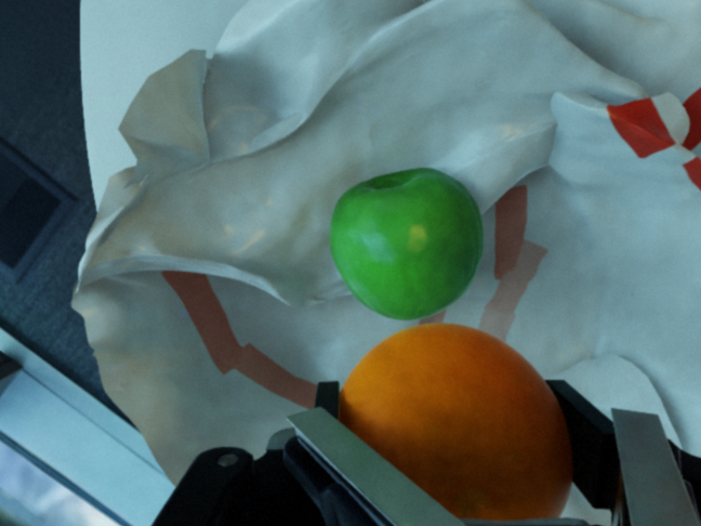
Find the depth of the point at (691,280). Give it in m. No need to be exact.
0.25 metres
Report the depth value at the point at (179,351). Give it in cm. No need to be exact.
26 centimetres
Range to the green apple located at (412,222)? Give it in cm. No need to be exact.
21 centimetres
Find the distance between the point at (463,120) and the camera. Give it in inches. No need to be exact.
9 inches
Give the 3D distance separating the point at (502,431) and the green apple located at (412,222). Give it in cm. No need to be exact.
11 centimetres
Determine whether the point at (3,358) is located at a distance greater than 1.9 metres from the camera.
No
